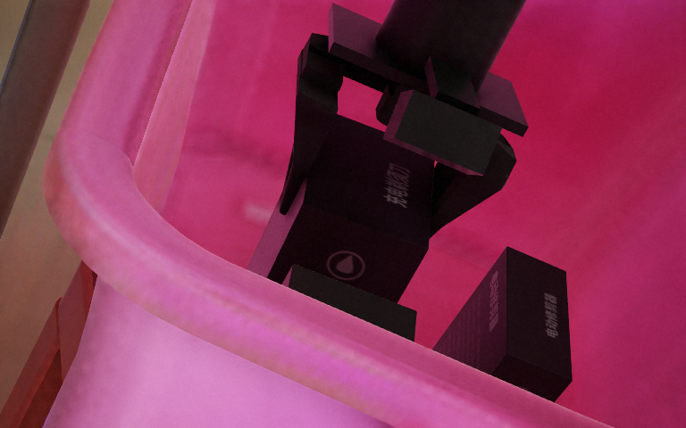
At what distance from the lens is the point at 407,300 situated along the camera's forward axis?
90.0 centimetres

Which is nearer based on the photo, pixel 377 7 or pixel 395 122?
pixel 395 122

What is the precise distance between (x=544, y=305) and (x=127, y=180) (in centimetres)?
38.4

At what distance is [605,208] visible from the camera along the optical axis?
92.9cm

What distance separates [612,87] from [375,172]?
10.79 inches

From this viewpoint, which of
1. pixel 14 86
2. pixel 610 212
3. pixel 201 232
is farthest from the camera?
pixel 610 212

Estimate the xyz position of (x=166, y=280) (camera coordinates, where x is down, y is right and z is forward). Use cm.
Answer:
(1.8, -4.8, 36.4)

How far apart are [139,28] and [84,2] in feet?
0.821

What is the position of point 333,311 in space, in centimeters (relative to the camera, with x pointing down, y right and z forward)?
(2.8, -0.3, 38.1)

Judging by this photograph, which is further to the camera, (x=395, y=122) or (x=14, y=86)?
(x=14, y=86)

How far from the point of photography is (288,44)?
89.2 centimetres

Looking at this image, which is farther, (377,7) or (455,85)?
(377,7)

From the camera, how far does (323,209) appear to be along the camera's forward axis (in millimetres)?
640

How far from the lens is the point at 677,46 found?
87.1 centimetres

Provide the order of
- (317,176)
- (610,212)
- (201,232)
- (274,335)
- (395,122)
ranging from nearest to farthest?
(274,335), (395,122), (317,176), (201,232), (610,212)

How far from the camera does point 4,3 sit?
66.41 inches

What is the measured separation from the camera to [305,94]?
0.631 m

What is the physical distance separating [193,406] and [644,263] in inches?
20.28

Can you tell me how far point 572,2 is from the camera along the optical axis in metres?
0.862

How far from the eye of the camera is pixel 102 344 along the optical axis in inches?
17.02

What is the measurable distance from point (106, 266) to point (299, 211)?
273 mm

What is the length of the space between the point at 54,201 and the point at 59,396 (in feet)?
0.377

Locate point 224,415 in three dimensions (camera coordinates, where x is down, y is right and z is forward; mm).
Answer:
(64, -37, 424)
